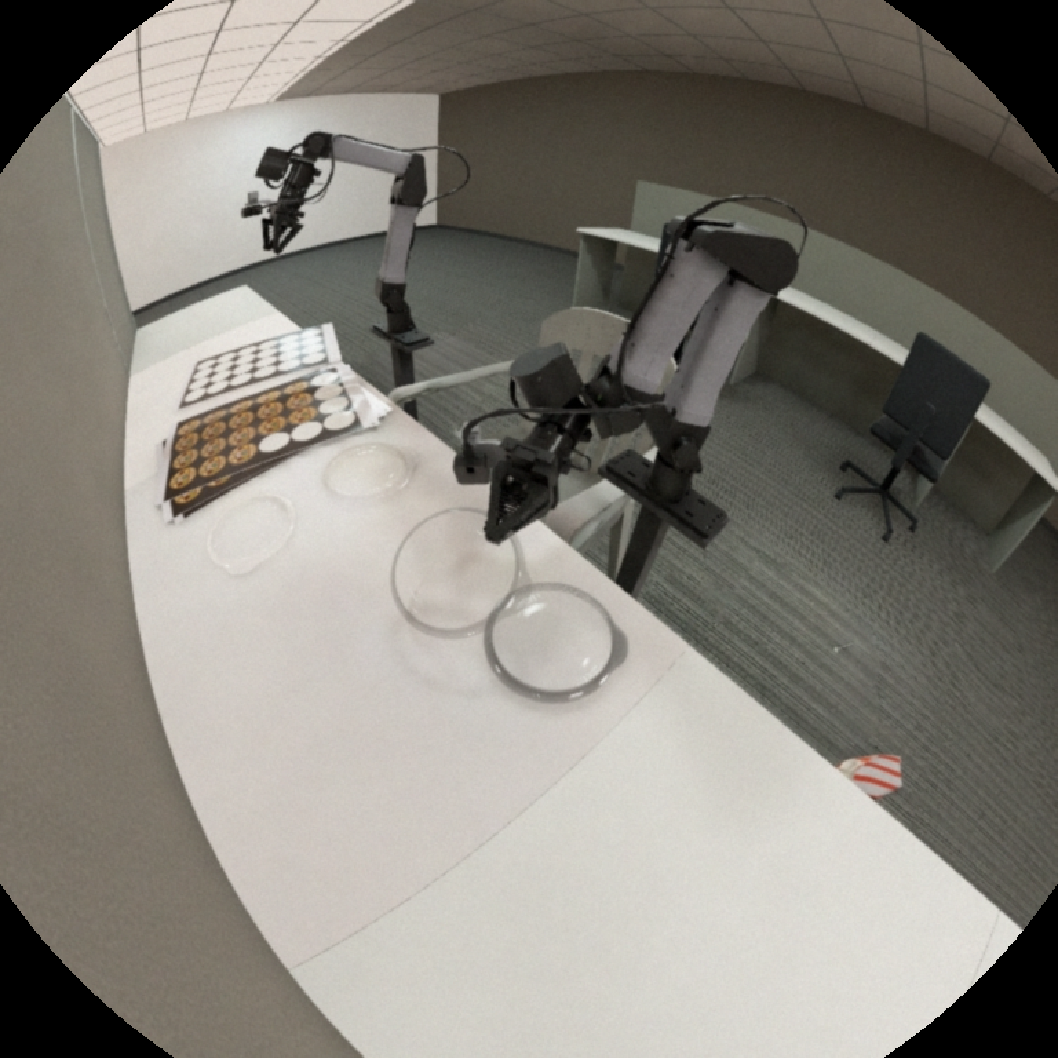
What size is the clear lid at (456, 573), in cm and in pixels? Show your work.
Actual size ≈ 15.4 cm
Opposite edges: (395, 604), (520, 541)
Size in pixels = √((520 − 395)² + (604 − 541)²) = 140 px
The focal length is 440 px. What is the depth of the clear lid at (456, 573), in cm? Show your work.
Distance from the camera = focal length × actual size ÷ size in pixels = 440 × 15.4 ÷ 140 = 48.4 cm
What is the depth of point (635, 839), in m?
0.340
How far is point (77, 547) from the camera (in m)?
0.331
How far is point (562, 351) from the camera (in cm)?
45.8
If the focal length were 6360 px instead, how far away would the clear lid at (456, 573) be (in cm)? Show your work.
Distance from the camera = focal length × actual size ÷ size in pixels = 6360 × 15.4 ÷ 140 = 699.6 cm
